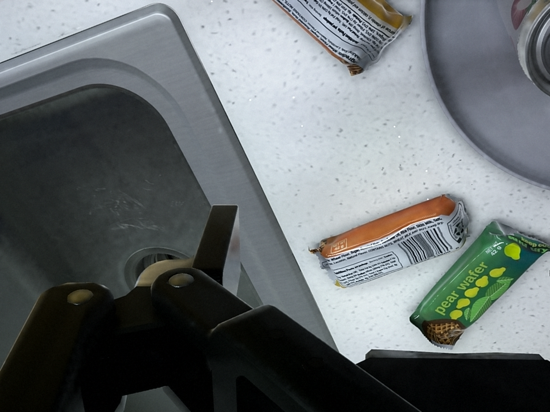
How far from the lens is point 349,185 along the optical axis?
1.430 feet

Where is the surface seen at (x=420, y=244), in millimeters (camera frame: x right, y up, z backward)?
(107, -28, -425)

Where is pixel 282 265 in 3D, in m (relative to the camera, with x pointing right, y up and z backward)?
(0.006, -0.050, -0.487)

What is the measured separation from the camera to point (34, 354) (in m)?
0.09

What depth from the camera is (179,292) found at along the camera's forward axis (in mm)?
109

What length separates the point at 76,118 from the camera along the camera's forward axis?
59.0 centimetres

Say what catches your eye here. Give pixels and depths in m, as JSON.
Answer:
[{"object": "green yellow snack bar", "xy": [475, 293], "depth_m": 0.450}, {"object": "orange snack bar", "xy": [397, 243], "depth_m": 0.427}]

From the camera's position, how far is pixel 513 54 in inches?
14.09

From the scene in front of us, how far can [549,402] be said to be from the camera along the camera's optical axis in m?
0.09

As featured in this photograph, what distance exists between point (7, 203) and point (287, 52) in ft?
1.45

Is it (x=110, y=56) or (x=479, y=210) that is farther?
(x=479, y=210)

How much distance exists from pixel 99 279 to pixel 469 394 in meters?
0.69

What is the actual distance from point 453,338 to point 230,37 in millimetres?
310

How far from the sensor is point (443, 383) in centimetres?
9.0

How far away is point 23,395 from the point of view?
0.275 feet

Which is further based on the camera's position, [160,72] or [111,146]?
[111,146]

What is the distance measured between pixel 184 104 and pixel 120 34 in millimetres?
63

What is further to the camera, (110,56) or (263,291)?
(263,291)
